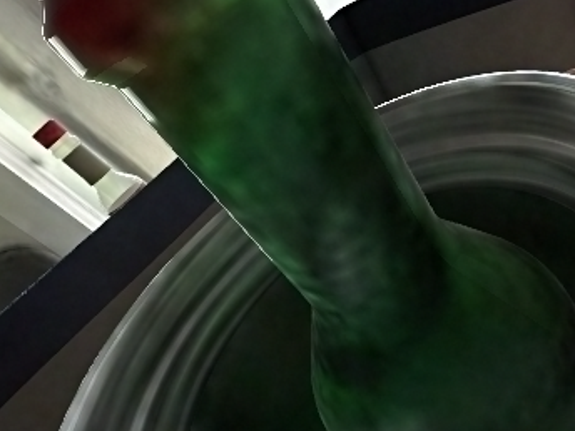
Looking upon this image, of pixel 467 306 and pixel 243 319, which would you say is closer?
pixel 467 306

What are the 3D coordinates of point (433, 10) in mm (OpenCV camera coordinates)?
(68, -90, 201)

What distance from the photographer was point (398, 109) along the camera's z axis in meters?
0.093

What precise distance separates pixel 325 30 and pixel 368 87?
0.718ft

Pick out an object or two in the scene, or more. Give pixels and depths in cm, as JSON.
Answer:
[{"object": "green bottle", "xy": [229, 15], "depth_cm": 4.0}]

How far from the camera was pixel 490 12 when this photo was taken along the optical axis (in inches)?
7.14

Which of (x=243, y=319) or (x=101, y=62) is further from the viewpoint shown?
(x=243, y=319)

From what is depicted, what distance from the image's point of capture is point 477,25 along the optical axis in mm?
190

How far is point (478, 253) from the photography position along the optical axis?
0.059 metres

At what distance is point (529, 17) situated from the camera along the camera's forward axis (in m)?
0.170

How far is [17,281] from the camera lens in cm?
141.3

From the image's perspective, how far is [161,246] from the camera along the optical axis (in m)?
0.202

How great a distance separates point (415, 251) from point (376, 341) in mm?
13

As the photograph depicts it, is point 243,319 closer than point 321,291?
No

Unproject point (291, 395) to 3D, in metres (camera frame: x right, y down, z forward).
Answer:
(0.002, 0.046, 0.111)

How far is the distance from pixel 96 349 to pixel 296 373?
0.110 m

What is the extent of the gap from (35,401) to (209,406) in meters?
0.117

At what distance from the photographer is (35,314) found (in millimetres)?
181
